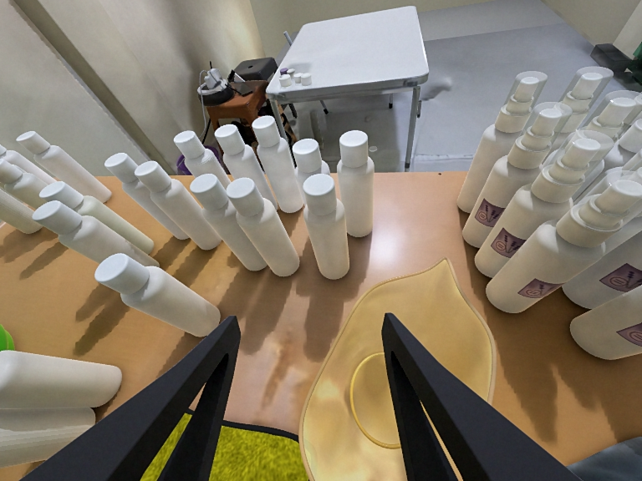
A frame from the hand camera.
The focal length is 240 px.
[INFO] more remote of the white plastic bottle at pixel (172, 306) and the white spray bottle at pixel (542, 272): the white plastic bottle
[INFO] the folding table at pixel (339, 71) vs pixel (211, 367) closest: pixel (211, 367)
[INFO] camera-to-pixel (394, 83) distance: 38.8 in
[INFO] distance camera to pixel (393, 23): 52.8 in
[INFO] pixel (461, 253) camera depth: 11.1 in
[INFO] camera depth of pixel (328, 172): 10.0 in
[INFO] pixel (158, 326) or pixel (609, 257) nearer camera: pixel (609, 257)
